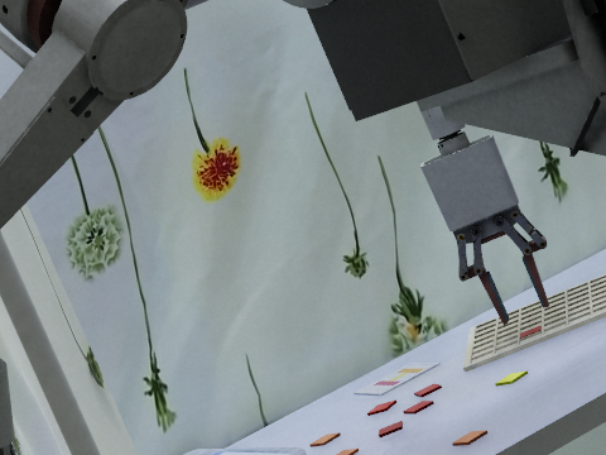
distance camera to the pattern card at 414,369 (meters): 2.23
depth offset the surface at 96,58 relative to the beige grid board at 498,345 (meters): -0.89
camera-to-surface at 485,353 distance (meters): 2.14
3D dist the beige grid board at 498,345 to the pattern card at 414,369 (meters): 0.12
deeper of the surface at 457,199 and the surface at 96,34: surface at 457,199
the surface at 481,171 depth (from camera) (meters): 2.11
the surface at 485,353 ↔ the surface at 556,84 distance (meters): 0.73
